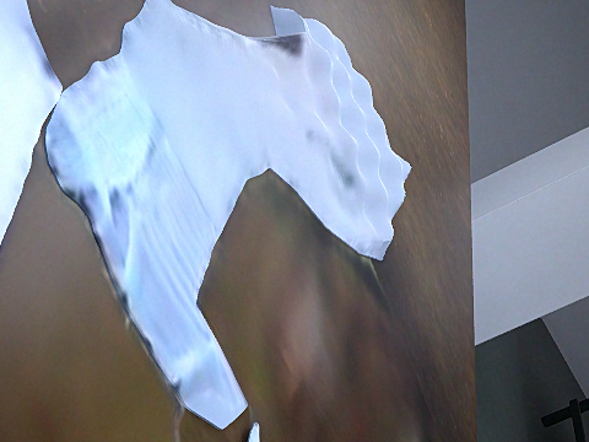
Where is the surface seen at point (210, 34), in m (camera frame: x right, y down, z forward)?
(-0.122, -0.270, 1.711)

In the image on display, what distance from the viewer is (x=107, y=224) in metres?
1.148

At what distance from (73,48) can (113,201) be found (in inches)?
8.07

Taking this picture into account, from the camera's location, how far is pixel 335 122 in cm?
204.0

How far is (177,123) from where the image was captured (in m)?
1.441

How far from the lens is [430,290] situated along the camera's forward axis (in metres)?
2.284

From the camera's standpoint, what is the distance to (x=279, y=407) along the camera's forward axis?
4.426 ft

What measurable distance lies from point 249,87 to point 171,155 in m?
0.422

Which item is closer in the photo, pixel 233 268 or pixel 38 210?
pixel 38 210

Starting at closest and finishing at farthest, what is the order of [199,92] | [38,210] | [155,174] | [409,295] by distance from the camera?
[38,210] → [155,174] → [199,92] → [409,295]

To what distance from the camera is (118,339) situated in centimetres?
108.0

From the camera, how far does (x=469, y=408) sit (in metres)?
2.141

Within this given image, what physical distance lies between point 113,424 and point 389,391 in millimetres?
811

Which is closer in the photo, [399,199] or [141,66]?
[141,66]

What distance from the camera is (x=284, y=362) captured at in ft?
4.675

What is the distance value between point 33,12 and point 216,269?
35.6 cm

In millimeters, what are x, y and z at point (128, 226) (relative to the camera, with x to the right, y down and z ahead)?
(-168, 6, 1188)
